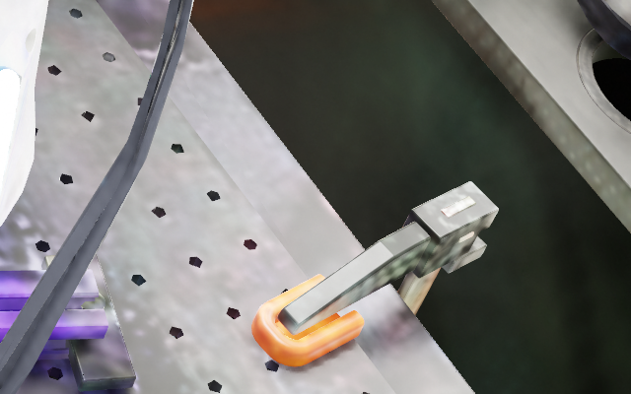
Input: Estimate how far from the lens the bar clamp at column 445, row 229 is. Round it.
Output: 0.80 meters.
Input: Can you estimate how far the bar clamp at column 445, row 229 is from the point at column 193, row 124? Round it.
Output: 0.12 meters.
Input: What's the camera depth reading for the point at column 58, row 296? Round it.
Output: 0.62 meters.
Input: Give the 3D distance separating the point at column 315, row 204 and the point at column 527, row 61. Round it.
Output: 0.17 meters.
